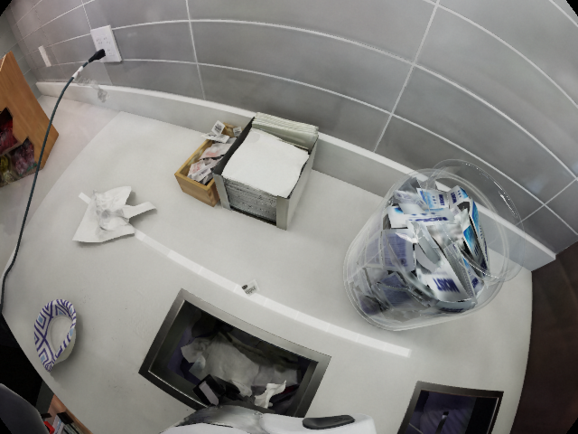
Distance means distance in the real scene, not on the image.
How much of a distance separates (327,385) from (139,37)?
0.82m

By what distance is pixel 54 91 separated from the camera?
69.2cm

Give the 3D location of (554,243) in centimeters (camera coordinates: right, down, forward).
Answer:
(69.1, 6.9, 35.1)

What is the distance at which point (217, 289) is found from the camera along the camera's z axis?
403 millimetres

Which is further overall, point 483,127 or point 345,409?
point 345,409

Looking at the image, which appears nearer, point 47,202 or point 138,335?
point 138,335

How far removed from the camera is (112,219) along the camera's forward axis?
427 mm

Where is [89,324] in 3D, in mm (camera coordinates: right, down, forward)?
(-397, 213, 334)

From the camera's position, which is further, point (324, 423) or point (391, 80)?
point (391, 80)

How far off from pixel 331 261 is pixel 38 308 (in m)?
0.69

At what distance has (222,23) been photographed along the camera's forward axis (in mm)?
321

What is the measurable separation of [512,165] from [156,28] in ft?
2.50

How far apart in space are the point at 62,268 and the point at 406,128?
0.78m

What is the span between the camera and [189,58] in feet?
1.35

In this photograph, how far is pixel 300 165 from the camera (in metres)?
0.41

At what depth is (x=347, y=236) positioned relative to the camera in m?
0.47

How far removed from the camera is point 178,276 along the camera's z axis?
1.336ft
